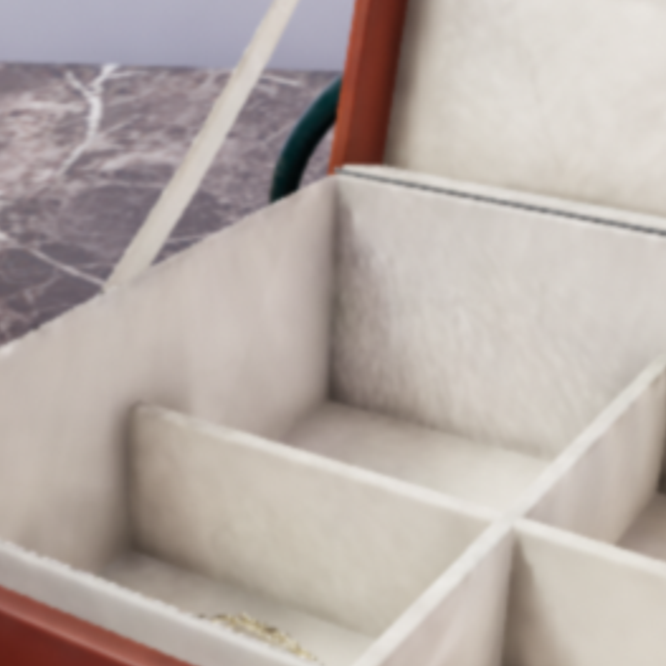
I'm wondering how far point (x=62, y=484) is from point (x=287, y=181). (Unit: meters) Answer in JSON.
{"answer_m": 0.153}
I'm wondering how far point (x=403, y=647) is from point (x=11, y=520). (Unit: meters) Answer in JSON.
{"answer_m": 0.084}
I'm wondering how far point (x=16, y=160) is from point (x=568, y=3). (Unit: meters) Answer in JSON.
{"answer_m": 0.283}
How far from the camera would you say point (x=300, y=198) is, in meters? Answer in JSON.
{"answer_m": 0.324}
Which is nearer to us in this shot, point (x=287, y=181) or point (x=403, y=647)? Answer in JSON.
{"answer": "point (x=403, y=647)"}
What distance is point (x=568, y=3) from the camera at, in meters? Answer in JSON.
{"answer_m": 0.332}
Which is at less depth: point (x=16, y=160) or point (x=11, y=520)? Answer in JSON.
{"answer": "point (x=11, y=520)"}
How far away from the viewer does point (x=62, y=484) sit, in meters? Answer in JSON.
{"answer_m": 0.269}
